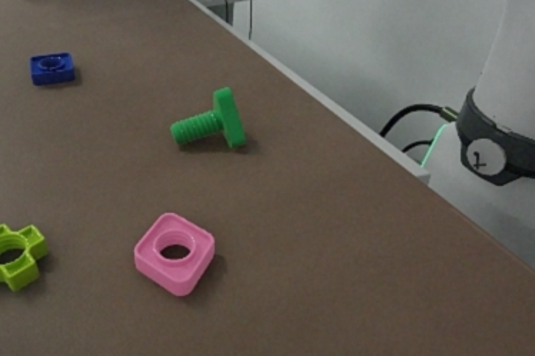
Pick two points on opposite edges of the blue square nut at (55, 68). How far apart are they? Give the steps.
True size ≈ 4.4 cm
Opposite edges: (30, 71), (74, 66)
Apparent size = √((74 − 30)² + (71 − 66)²) = 44 px
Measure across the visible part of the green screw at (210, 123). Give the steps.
True size ≈ 5.8 cm
Opposite edges: (173, 135), (238, 115)
Apparent size = √((238 − 173)² + (135 − 115)²) = 68 px
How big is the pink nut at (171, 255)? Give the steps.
True size ≈ 4.4 cm
Opposite edges: (155, 281), (193, 224)
Apparent size = √((193 − 155)² + (281 − 224)²) = 69 px
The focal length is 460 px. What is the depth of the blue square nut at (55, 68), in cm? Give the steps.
Depth = focal length × true size / apparent size = 460 × 4.4 / 44 = 46.0 cm
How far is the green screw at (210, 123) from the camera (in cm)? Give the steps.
Depth = focal length × true size / apparent size = 460 × 5.8 / 68 = 39.2 cm
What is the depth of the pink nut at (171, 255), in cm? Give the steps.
Depth = focal length × true size / apparent size = 460 × 4.4 / 69 = 29.3 cm
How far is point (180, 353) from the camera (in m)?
0.246
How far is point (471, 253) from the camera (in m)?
0.307
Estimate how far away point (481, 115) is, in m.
0.413
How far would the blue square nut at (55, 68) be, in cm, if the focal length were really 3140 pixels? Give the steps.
Depth = focal length × true size / apparent size = 3140 × 4.4 / 44 = 314.0 cm
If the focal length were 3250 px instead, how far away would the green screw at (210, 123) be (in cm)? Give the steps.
Depth = focal length × true size / apparent size = 3250 × 5.8 / 68 = 277.2 cm
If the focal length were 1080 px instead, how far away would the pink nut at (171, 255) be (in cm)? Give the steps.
Depth = focal length × true size / apparent size = 1080 × 4.4 / 69 = 68.9 cm
